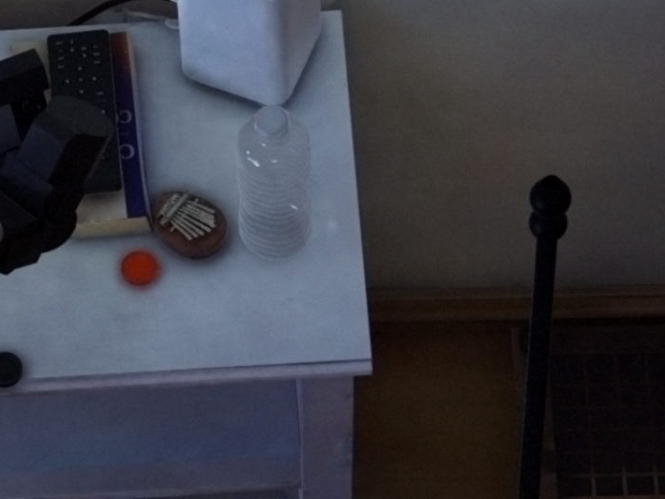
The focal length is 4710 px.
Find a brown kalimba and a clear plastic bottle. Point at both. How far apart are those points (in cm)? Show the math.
Brown kalimba: at (202, 226), depth ≈ 410.3 cm
Clear plastic bottle: at (270, 190), depth ≈ 399.8 cm
Difference in the image plane ≈ 6.5 cm
Depth difference = 410.3 − 399.8 = 10.5 cm
Straight-line distance = √(difference in the image plane² + depth difference²) = √(6.5² + 10.5²) = 12.3 cm
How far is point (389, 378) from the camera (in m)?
4.74
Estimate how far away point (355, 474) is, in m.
4.69
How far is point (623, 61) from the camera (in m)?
4.39
